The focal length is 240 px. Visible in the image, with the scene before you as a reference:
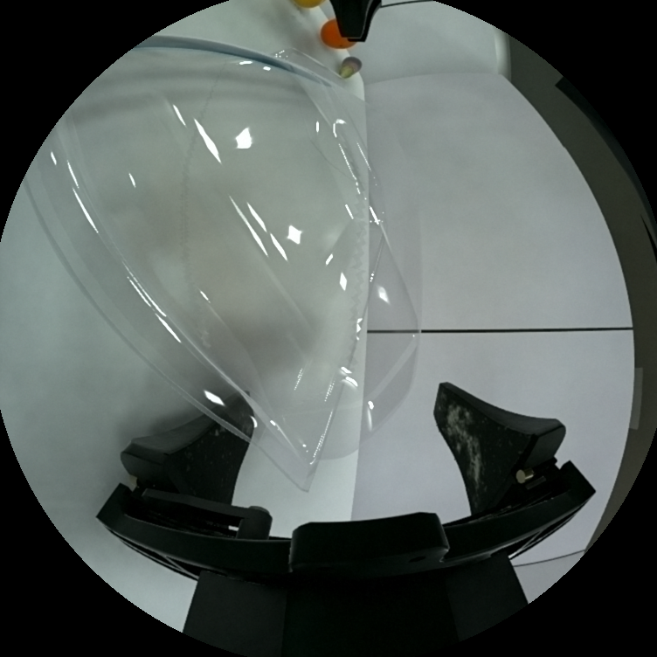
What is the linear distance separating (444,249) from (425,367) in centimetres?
17.8

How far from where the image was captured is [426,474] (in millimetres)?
269

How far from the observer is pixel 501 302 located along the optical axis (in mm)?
263

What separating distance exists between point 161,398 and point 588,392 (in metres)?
0.457

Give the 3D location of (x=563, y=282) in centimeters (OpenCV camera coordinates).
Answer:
(34.7, -6.6, 21.7)

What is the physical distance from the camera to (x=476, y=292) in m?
0.282

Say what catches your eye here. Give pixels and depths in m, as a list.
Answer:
- clear zip bag [253,203]: 0.035 m

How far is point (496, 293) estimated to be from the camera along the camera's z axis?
268 millimetres

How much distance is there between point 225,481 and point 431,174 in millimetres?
493

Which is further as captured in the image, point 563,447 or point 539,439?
point 563,447

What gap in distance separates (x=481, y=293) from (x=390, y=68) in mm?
788

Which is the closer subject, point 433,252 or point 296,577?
point 296,577

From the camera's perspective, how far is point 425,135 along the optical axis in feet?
1.178

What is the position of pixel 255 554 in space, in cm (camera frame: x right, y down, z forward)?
(-1.3, 3.9, 2.6)

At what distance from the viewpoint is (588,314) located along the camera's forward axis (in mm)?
191

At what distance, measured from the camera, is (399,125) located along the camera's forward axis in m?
0.390

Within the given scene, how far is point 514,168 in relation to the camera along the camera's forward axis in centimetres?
26.6

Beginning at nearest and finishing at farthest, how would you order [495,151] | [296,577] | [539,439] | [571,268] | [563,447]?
[296,577] → [539,439] → [563,447] → [571,268] → [495,151]
